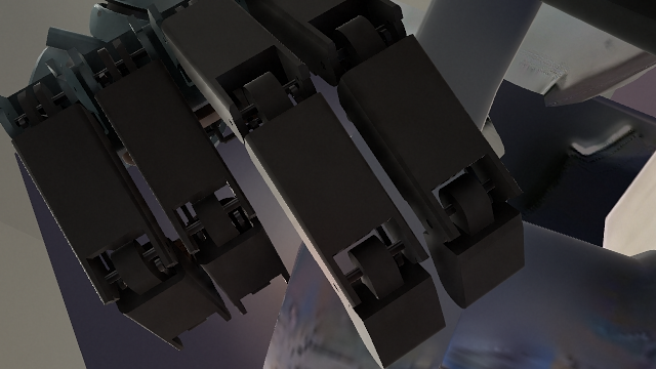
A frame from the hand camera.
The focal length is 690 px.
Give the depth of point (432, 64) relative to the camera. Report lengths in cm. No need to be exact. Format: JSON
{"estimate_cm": 16}
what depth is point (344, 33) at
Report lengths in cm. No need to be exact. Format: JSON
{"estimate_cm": 17}
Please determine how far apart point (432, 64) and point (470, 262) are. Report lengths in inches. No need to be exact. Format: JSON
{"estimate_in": 2}
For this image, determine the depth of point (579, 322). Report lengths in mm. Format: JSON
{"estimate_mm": 183}
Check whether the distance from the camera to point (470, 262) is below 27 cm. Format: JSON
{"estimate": true}
